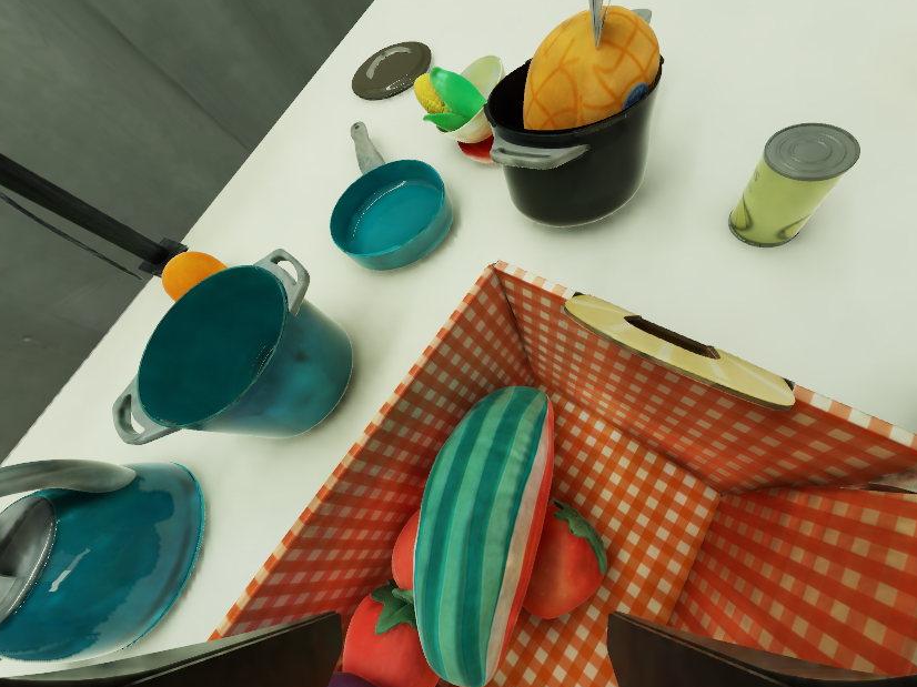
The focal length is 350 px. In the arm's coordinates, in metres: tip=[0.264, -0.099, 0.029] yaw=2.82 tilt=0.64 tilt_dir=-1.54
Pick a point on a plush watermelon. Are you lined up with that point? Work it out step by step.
Plush watermelon: pixel (499, 474)
Where the gripper would land, going straight down: (503, 592)
Offset right in the picture ≈ -0.001 m
Offset up in the picture ≈ 0.041 m
Picture right, in the arm's axes = (cos(yaw), sin(yaw)) = (cos(2.82), sin(2.82)) = (-0.949, 0.316)
Picture up, in the arm's axes = (-sin(yaw), cos(yaw)) = (-0.316, -0.949)
Move = offset right × picture right + offset up × picture up = -0.001 × (-0.949, 0.316) + 0.041 × (-0.316, -0.949) = (-0.012, -0.039) m
Goal = tip + move = (0.264, -0.099) + (-0.012, -0.039) = (0.252, -0.138) m
Distance to move = √((-0.012)² + (-0.039)²) = 0.041 m
Lined up (within 0.02 m)? 0.041 ≥ 0.02, so no
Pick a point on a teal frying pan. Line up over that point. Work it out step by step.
Teal frying pan: pixel (420, 211)
Where the gripper would land, going straight down: (503, 592)
Offset right in the picture ≈ -0.096 m
Offset up in the picture ≈ 0.282 m
Picture right, in the arm's axes = (cos(yaw), sin(yaw)) = (cos(2.82), sin(2.82)) = (-0.949, 0.316)
Picture up, in the arm's axes = (-sin(yaw), cos(yaw)) = (-0.316, -0.949)
Move = offset right × picture right + offset up × picture up = -0.096 × (-0.949, 0.316) + 0.282 × (-0.316, -0.949) = (0.002, -0.298) m
Goal = tip + move = (0.264, -0.099) + (0.002, -0.298) = (0.266, -0.397) m
Distance to move = √(0.002² + (-0.298)²) = 0.298 m
Lined up before the move (within 0.02 m)? 0.298 ≥ 0.02, so no
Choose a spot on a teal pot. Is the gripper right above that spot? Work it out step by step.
Teal pot: pixel (278, 385)
Where the gripper would land, going straight down: (503, 592)
Offset right in the picture ≈ -0.146 m
Offset up in the picture ≈ 0.095 m
Picture right, in the arm's axes = (cos(yaw), sin(yaw)) = (cos(2.82), sin(2.82)) = (-0.949, 0.316)
Picture up, in the arm's axes = (-sin(yaw), cos(yaw)) = (-0.316, -0.949)
Move = offset right × picture right + offset up × picture up = -0.146 × (-0.949, 0.316) + 0.095 × (-0.316, -0.949) = (0.109, -0.136) m
Goal = tip + move = (0.264, -0.099) + (0.109, -0.136) = (0.373, -0.235) m
Distance to move = √(0.109² + (-0.136)²) = 0.174 m
Lined up (within 0.02 m)? 0.174 ≥ 0.02, so no
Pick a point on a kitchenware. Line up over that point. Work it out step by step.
Kitchenware: pixel (17, 537)
Where the gripper would land, going straight down: (503, 592)
Offset right in the picture ≈ -0.299 m
Offset up in the picture ≈ 0.009 m
Picture right, in the arm's axes = (cos(yaw), sin(yaw)) = (cos(2.82), sin(2.82)) = (-0.949, 0.316)
Picture up, in the arm's axes = (-sin(yaw), cos(yaw)) = (-0.316, -0.949)
Move = offset right × picture right + offset up × picture up = -0.299 × (-0.949, 0.316) + 0.009 × (-0.316, -0.949) = (0.281, -0.103) m
Goal = tip + move = (0.264, -0.099) + (0.281, -0.103) = (0.545, -0.202) m
Distance to move = √(0.281² + (-0.103)²) = 0.299 m
Lined up before the move (within 0.02 m)? 0.299 ≥ 0.02, so no
